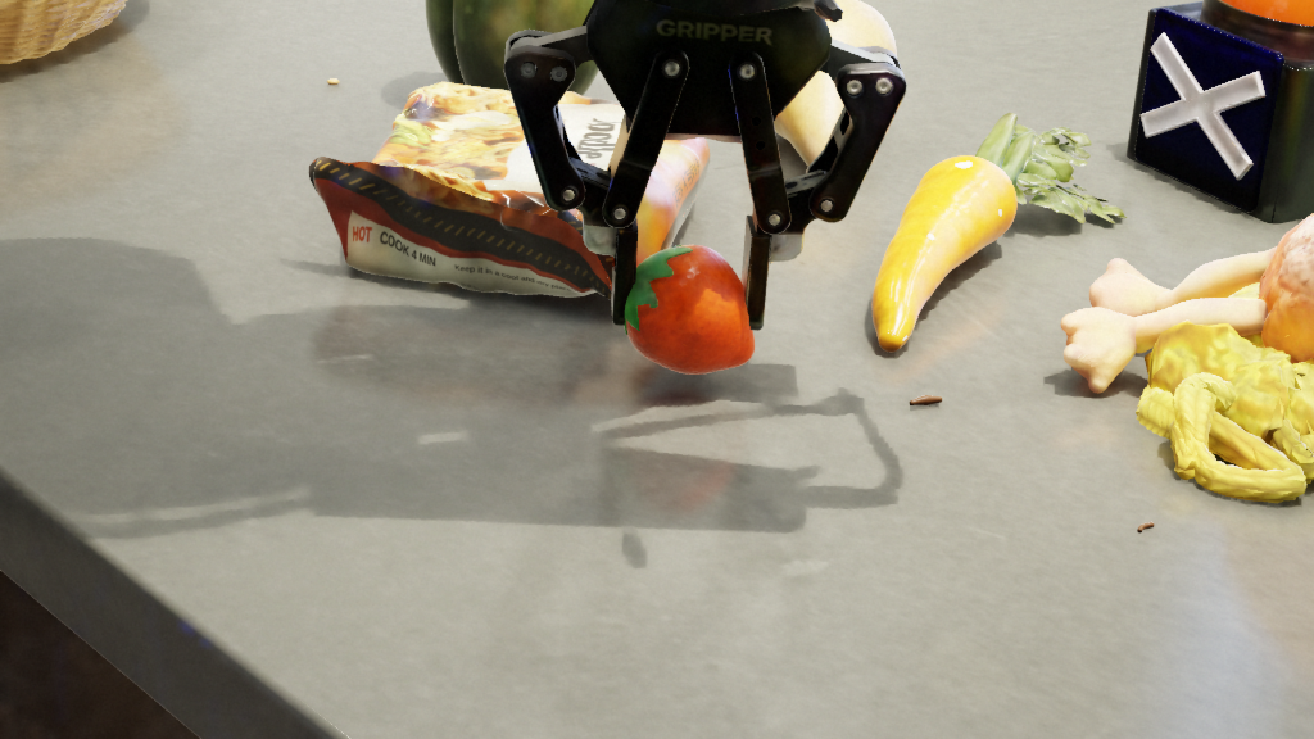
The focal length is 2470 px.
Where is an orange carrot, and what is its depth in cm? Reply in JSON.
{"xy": [954, 213], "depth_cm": 97.5}
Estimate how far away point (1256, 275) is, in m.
0.893
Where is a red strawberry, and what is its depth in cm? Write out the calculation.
Pixel: (702, 316)
Edge pixels: (670, 247), (698, 374)
Size in the image = sqrt((698 - 670)^2 + (374 - 247)^2) = 130 px
Actual size ≈ 4.6 cm
Distance from the camera = focal length * actual size / size in the image = 2470 * 4.6 / 130 = 87.4 cm
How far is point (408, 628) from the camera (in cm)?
72.4
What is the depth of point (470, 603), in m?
0.739
